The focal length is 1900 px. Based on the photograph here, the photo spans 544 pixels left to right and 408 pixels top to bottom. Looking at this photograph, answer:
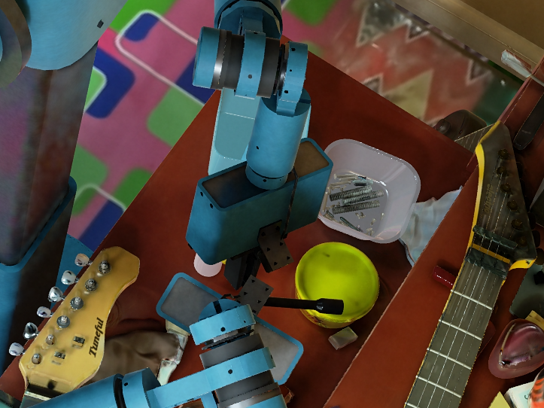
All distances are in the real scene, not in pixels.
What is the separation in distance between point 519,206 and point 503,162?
0.185 feet

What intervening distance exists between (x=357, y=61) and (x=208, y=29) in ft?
5.250

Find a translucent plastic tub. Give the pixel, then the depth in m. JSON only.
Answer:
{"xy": [373, 163], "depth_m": 2.204}

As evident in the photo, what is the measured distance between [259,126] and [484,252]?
9.75 inches

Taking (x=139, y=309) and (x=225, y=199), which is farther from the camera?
(x=139, y=309)

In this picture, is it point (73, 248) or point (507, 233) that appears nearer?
point (507, 233)

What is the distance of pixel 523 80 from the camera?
339.2cm

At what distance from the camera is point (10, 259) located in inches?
81.96

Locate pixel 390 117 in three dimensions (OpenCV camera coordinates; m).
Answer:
(0.142, -0.103, 2.271)

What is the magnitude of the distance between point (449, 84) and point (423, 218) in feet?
3.881

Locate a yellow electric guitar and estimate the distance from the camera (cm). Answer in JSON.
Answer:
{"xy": [503, 227], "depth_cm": 185.2}

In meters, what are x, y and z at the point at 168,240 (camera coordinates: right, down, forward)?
(-0.117, 0.041, 2.136)

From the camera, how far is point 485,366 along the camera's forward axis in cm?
183.4

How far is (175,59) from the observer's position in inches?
128.21

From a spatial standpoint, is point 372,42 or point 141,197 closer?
point 141,197

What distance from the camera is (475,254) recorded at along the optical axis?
1.805 metres

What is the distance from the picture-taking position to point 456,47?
339.6 cm

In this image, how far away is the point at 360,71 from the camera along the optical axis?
10.932ft

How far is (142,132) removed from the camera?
3.176m
